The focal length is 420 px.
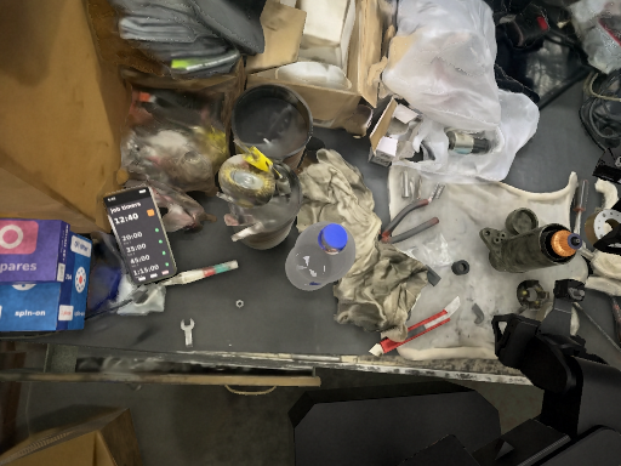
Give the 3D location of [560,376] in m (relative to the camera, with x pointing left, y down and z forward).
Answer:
(-0.285, 0.164, 0.476)

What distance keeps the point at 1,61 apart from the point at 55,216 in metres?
0.257

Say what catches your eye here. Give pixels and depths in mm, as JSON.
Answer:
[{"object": "small box", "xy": [389, 147], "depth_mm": 725}, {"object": "grey metal motor housing", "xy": [522, 238], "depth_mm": 666}]

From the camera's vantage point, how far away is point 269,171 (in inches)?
23.05

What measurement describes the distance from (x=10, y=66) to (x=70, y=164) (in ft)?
0.546

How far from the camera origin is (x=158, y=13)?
0.516 meters

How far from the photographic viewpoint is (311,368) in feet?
2.565

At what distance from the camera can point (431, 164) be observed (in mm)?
749

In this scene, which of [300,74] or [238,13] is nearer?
[238,13]

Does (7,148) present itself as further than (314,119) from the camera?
No

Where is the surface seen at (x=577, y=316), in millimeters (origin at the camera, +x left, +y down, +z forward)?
(-469, 146, 734)

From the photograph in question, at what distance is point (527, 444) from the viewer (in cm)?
45.6

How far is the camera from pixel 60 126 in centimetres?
48.3

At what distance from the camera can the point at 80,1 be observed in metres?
0.497

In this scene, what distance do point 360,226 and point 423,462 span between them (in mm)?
355

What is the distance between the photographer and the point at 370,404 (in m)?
1.183

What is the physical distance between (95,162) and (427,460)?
56.2cm
